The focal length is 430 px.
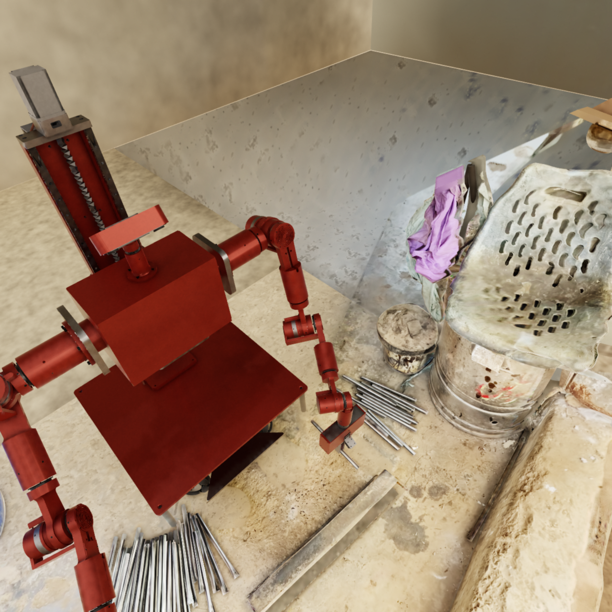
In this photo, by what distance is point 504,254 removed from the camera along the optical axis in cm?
138.0

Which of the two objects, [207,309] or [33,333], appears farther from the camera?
[33,333]

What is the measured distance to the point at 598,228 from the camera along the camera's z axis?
1.229 m

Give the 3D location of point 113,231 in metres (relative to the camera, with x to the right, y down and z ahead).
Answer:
(-0.378, -0.146, 0.838)

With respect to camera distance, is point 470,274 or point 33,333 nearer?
point 470,274

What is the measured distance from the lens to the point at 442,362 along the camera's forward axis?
4.831 feet

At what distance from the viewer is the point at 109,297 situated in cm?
94.8

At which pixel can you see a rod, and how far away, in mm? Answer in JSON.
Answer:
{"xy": [206, 545], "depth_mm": 1297}

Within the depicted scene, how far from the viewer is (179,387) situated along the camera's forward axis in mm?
1424

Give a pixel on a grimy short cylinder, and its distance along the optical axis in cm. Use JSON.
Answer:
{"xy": [412, 332], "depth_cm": 157.4}

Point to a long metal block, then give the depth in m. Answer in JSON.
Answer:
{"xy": [345, 526], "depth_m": 1.241}

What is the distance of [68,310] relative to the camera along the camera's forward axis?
2105 mm

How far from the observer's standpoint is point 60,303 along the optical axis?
2.146 metres

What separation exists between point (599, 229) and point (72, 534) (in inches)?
60.08

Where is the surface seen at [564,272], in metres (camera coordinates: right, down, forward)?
(0.802, -0.103, 1.324)

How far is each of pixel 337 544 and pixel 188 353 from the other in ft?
2.561

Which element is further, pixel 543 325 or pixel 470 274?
pixel 470 274

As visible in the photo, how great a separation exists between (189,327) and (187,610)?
798mm

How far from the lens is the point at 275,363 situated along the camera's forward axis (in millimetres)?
1468

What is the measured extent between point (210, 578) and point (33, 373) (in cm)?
79.3
